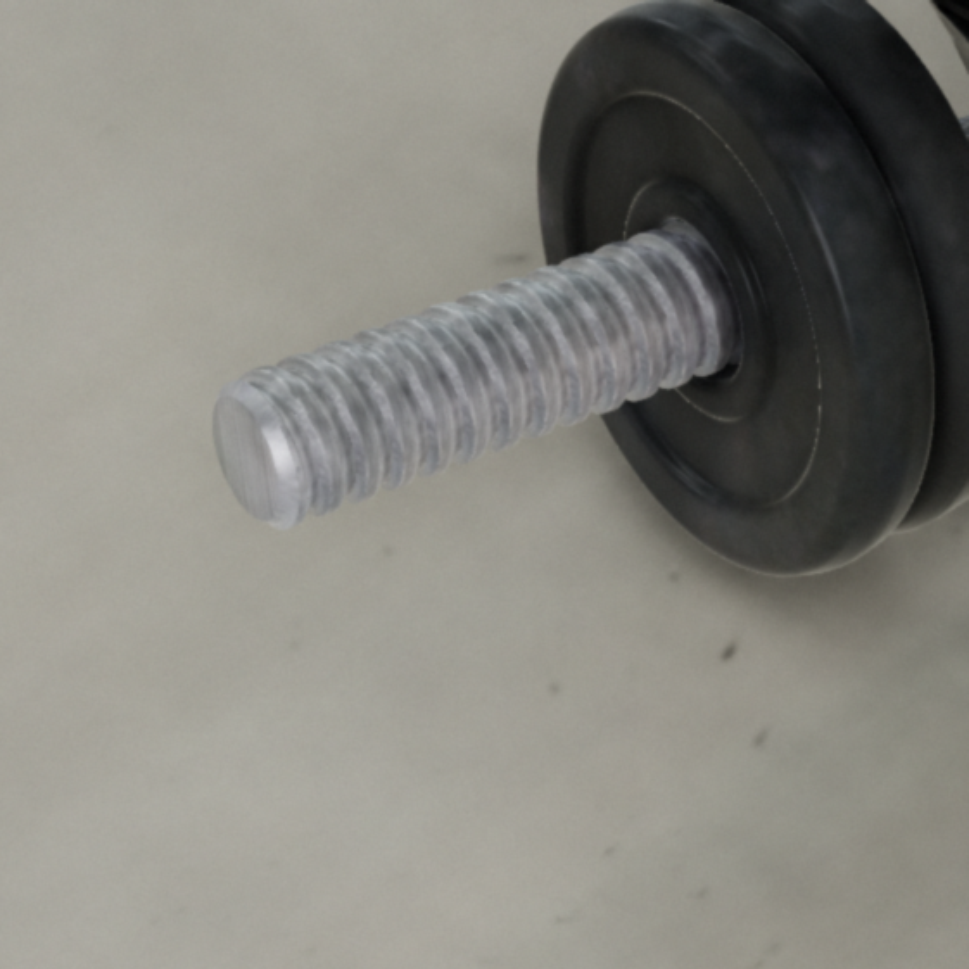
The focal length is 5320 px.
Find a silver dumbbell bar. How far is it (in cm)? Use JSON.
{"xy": [553, 318], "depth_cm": 80.7}
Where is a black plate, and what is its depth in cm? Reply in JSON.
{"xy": [740, 477], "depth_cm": 83.8}
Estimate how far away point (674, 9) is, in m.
0.81
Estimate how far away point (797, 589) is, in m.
0.85
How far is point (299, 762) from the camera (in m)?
0.83
